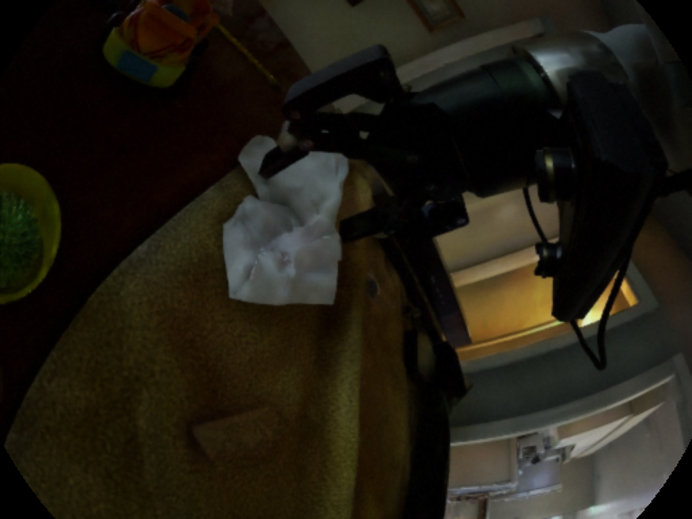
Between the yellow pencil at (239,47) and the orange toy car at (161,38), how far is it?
19.7 cm

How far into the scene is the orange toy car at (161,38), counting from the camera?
10.8 cm

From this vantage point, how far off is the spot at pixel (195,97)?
18.7 cm

